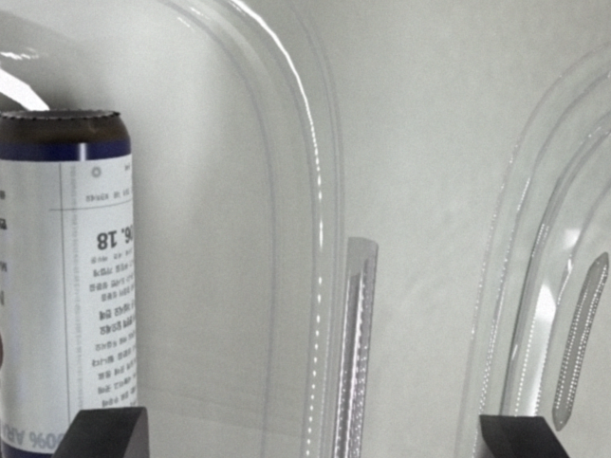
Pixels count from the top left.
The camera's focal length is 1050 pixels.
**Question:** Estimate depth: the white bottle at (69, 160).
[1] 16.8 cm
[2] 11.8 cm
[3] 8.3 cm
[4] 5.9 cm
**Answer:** [1]

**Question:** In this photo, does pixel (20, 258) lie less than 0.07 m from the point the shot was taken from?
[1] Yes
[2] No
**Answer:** [2]

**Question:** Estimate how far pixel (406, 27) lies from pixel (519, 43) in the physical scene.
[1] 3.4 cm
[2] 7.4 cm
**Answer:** [1]

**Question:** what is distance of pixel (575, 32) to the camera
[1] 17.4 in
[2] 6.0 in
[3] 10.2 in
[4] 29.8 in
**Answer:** [3]

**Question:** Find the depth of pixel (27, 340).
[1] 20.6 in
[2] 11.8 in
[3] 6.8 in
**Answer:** [3]

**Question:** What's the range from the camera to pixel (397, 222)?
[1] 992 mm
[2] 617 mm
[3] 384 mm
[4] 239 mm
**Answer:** [4]

